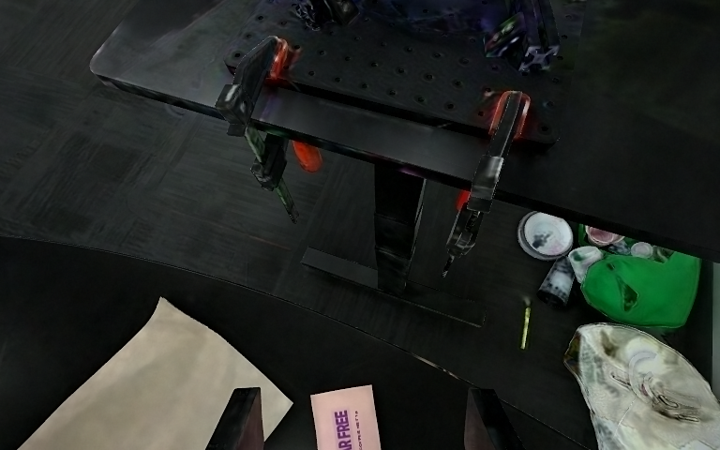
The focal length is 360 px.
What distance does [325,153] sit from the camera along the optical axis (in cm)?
144.9

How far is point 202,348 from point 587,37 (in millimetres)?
410

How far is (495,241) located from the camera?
4.139 feet

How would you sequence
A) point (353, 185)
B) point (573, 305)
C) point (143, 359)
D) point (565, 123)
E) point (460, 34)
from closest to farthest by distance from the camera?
point (143, 359) < point (565, 123) < point (460, 34) < point (573, 305) < point (353, 185)

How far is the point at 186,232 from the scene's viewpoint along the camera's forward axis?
1.359 meters

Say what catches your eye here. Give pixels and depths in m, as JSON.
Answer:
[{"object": "mottled tumbler", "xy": [553, 289], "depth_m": 1.108}, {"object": "white plate", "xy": [549, 227], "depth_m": 1.259}]

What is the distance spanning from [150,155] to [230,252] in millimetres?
590

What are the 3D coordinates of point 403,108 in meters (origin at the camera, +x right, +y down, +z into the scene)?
(0.037, -0.098, 0.305)

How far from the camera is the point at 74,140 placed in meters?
1.566

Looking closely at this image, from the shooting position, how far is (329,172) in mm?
1415

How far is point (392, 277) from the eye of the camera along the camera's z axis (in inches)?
38.44

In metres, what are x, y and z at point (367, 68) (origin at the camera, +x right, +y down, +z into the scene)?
(0.007, -0.139, 0.324)

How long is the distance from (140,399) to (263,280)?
3.537 ft

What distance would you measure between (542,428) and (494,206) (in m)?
1.190

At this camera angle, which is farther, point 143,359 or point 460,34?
point 460,34

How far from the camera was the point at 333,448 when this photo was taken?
0.199 metres

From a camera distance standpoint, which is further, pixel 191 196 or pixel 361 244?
pixel 191 196

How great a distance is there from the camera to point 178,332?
0.741 ft
